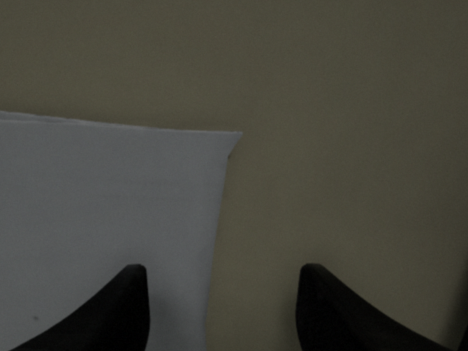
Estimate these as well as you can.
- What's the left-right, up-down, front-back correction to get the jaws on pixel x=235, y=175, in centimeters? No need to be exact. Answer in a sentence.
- My fingers reach pixel x=235, y=175 once I move 0 cm to the right, 3 cm up and 2 cm forward.
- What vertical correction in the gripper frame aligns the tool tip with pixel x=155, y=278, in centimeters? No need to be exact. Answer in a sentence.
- The up/down offset of pixel x=155, y=278 from the tool axis, in the tool frame, is 1 cm down.
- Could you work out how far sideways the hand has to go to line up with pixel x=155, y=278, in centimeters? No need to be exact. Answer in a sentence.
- Taken left-right from the claw, pixel x=155, y=278 is located 3 cm to the left.
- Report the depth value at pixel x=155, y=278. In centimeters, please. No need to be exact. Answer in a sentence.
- The camera sees pixel x=155, y=278 at a depth of 15 cm.
